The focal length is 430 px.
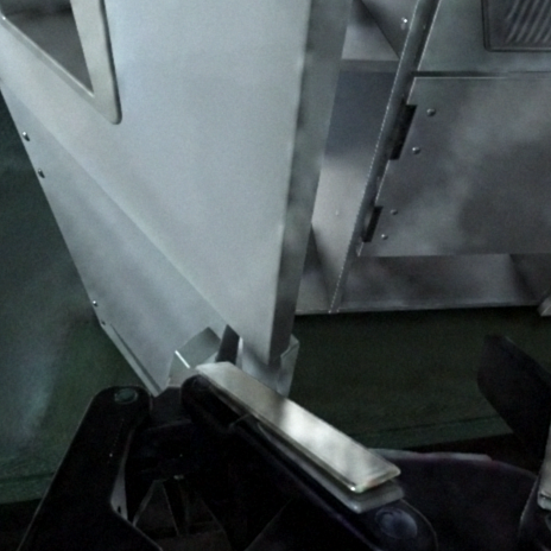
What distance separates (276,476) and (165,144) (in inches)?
3.23

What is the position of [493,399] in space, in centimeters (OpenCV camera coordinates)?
(7.3, 4.1, 15.1)

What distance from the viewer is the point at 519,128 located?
31.1 centimetres

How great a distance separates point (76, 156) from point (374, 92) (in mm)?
230

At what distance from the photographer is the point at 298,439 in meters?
0.079

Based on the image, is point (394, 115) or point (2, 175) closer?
point (394, 115)

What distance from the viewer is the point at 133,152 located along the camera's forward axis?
0.429 ft

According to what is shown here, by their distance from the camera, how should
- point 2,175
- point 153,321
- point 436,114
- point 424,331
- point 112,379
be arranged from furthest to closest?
point 2,175 > point 424,331 > point 112,379 > point 436,114 > point 153,321

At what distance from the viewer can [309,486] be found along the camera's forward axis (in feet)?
0.250

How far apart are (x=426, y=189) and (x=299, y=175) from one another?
30.2 cm

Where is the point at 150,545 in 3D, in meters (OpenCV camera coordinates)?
(-0.020, 0.041, 0.070)

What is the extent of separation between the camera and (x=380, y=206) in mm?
360

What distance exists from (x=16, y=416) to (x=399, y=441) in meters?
0.444

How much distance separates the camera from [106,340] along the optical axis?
0.495m

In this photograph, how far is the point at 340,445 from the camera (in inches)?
3.02

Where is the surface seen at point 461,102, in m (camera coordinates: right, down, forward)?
(0.128, -0.120, 0.289)

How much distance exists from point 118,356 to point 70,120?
0.363 m

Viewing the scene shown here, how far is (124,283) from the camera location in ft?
0.873

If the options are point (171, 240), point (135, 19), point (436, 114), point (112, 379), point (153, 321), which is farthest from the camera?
point (112, 379)

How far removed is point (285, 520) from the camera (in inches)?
3.08

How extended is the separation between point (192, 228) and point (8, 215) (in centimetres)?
62.2

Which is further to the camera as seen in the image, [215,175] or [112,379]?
[112,379]

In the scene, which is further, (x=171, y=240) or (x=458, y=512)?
(x=171, y=240)
